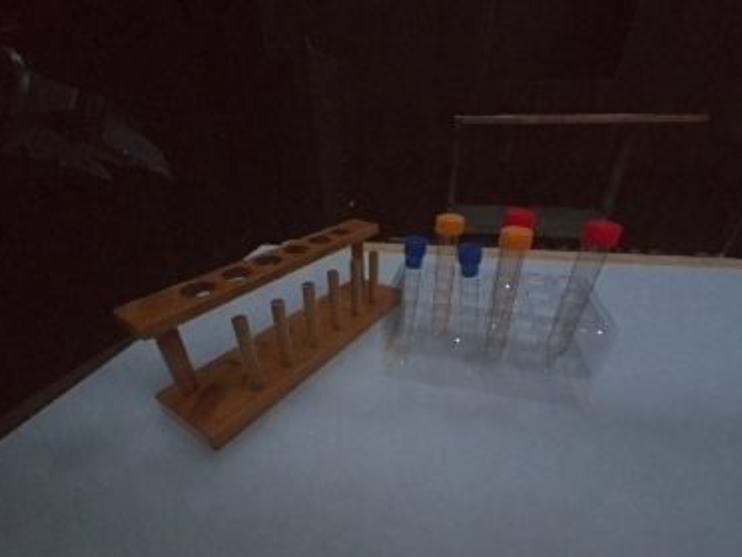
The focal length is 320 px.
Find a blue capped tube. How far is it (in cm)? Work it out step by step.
Location: (409, 274)
Endpoints: (408, 299), (414, 257)
Apparent span = sqrt((414 - 408)**2 + (299 - 257)**2) = 42 px
Physical span ~ 3.1 cm
Depth = focal length * physical span / apparent span = 320 * 3.1 / 42 = 23.6 cm
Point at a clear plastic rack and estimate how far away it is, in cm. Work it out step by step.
Location: (591, 352)
Endpoints: (381, 310), (611, 349)
Apparent span = sqrt((611 - 381)**2 + (349 - 310)**2) = 233 px
Physical span ~ 15.5 cm
Depth = focal length * physical span / apparent span = 320 * 15.5 / 233 = 21.3 cm
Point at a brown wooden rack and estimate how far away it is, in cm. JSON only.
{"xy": [216, 418], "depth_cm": 21.2}
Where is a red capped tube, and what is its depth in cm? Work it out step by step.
Location: (579, 274)
Endpoints: (574, 303), (595, 245)
Apparent span = sqrt((595 - 574)**2 + (303 - 245)**2) = 62 px
Physical span ~ 4.1 cm
Depth = focal length * physical span / apparent span = 320 * 4.1 / 62 = 21.2 cm
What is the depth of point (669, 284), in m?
0.41
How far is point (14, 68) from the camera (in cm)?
22.6
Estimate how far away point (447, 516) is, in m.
0.18
